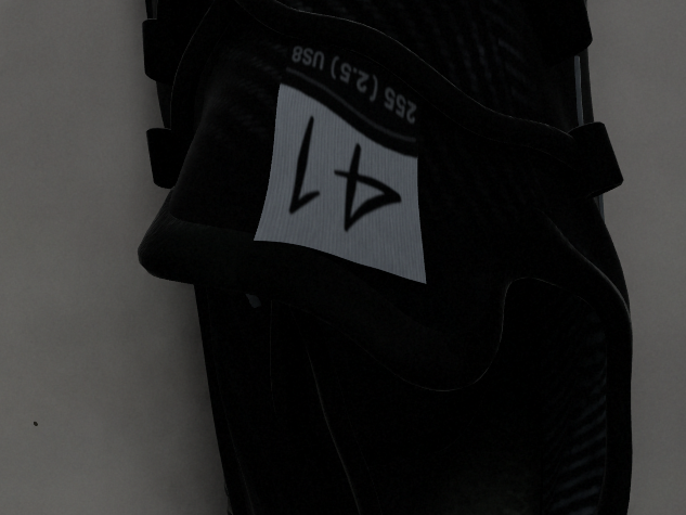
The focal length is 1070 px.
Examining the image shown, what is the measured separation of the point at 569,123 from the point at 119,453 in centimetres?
14.2

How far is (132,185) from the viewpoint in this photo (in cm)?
25.8

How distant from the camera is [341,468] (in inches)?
7.43

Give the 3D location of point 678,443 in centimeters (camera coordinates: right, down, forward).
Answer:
(7.5, 4.2, 24.4)

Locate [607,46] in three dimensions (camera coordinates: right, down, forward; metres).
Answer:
(0.058, -0.046, 0.241)

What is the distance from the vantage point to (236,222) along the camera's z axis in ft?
0.452

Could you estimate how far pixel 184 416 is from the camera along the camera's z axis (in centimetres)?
25.9

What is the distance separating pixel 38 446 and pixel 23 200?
62 millimetres

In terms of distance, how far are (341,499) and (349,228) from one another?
0.216ft

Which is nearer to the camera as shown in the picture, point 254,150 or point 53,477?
point 254,150

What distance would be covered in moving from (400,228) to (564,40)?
0.045 metres

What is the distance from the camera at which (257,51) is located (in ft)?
0.523

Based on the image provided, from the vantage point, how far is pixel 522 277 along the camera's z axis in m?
0.160

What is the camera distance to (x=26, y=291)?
26.3cm

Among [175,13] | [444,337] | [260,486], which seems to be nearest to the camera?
[444,337]

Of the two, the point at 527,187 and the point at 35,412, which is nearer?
the point at 527,187

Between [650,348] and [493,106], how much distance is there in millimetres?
105

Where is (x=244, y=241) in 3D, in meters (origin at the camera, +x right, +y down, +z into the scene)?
(-0.012, -0.002, 0.135)

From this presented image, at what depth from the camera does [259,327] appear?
19.7 centimetres

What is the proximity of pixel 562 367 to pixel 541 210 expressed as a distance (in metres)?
0.053

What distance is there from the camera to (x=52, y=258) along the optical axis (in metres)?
0.262

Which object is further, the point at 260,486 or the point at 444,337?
the point at 260,486

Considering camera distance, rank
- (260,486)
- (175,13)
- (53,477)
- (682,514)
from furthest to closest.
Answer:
(53,477) → (682,514) → (260,486) → (175,13)
